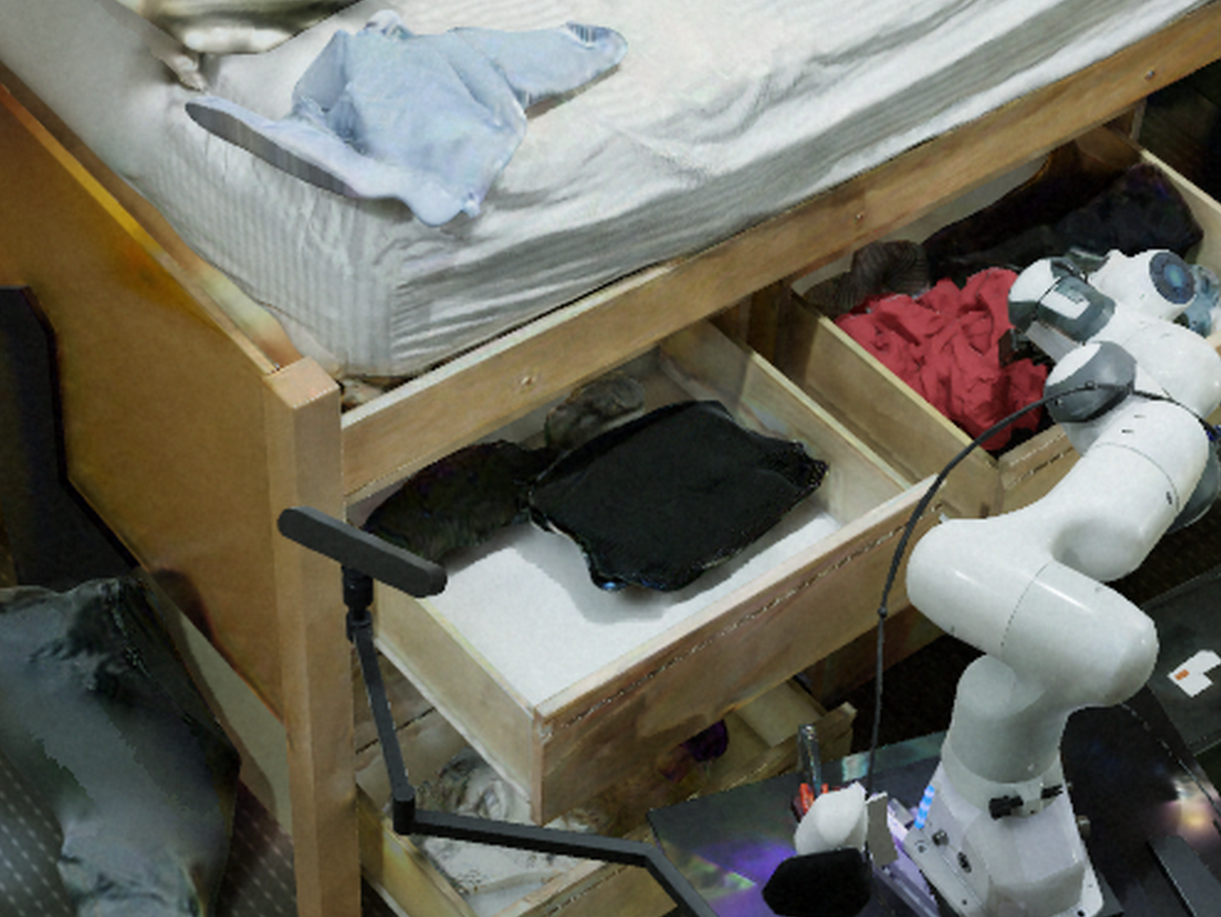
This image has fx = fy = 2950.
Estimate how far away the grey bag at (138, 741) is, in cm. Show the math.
Actual size ≈ 26.5 cm
Opposite edges: (39, 793), (208, 706)
Apparent size = √((208 - 39)² + (793 - 706)²) = 190 px
Depth = focal length · actual size / apparent size = 2950 · 26.5 / 190 = 411.4 cm
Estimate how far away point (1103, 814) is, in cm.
318.2
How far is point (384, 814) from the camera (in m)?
3.82
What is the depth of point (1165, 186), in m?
4.00
